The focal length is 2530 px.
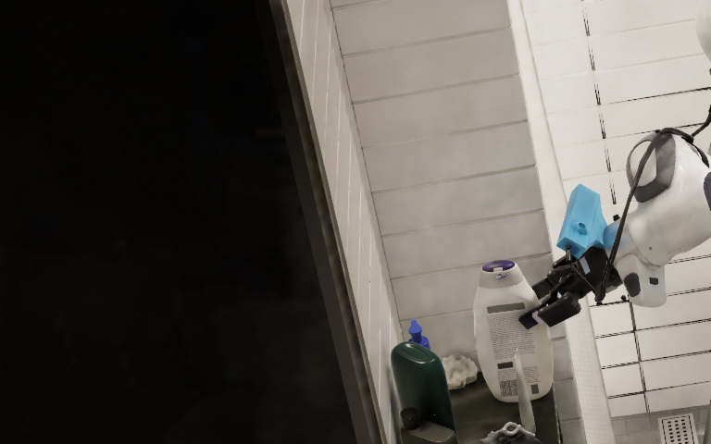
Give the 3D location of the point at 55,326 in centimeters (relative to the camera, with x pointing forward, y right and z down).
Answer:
(374.0, -44.4, 15.5)

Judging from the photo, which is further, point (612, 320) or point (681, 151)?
point (612, 320)

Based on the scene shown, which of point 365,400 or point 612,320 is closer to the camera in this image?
point 365,400

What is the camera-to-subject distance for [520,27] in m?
3.66

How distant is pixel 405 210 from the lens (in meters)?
3.62

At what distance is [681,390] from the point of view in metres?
5.11

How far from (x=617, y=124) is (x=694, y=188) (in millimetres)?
1378

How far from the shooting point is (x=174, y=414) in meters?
3.82

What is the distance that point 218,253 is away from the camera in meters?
3.67

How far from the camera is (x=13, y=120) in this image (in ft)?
11.68

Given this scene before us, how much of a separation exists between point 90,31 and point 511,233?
26.31 inches

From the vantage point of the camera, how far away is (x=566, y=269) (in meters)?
3.58

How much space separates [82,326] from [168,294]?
0.461 ft

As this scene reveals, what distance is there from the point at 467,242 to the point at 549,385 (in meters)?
0.24

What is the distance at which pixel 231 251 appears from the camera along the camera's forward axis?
3.67m

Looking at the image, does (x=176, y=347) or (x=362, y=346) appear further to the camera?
(x=176, y=347)

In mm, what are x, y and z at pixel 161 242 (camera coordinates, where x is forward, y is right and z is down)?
(3663, -281, 30)
